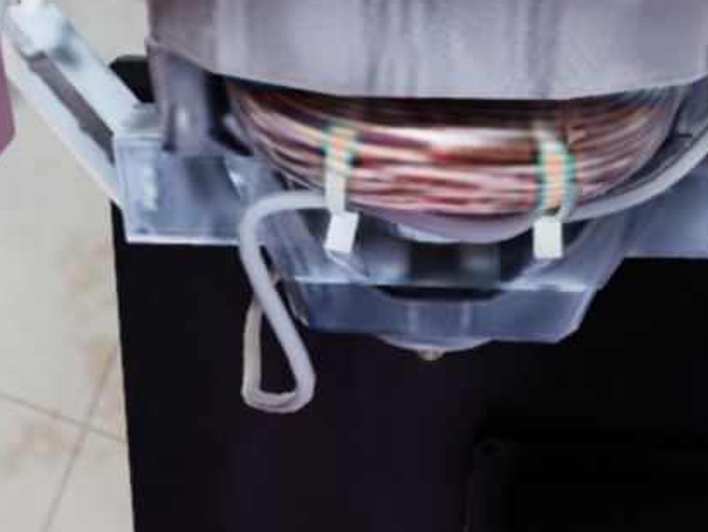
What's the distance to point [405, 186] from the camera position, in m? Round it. Roughly 0.13 m
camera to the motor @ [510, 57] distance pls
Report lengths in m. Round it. Roughly 0.12 m
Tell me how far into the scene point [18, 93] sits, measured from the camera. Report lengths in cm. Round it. Roughly 87 cm
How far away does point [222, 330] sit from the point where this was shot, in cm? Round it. Roughly 58 cm
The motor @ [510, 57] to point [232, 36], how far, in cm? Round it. Roughly 3 cm
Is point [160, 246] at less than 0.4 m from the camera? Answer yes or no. No
